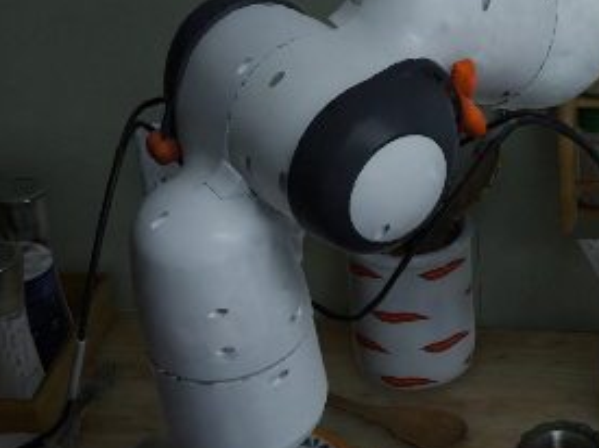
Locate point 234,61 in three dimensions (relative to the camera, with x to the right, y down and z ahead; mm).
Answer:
(-39, -97, 1013)

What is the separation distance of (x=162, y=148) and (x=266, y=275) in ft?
0.37

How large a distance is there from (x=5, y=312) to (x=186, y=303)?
84.9 centimetres

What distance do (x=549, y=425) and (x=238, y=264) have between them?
832mm

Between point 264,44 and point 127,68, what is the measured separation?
90.9 centimetres

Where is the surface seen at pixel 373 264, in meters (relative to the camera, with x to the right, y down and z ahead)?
(0.079, 0.043, 1.789)

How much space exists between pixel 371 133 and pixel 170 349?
19.8 cm

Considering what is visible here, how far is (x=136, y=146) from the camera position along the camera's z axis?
1.94 meters

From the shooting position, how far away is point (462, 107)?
1.01 metres

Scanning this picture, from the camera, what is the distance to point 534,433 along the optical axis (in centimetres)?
174.7

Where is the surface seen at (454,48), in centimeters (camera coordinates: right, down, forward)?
(9.3, -10.5, 101.3)

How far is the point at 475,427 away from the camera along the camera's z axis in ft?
5.91

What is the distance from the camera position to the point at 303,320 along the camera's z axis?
3.466 ft

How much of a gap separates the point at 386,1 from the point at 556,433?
2.780 ft

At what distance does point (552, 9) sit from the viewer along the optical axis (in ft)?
3.43

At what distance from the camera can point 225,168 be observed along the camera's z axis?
1016mm

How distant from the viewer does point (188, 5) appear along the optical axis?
1840mm

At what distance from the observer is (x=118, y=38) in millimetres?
1881
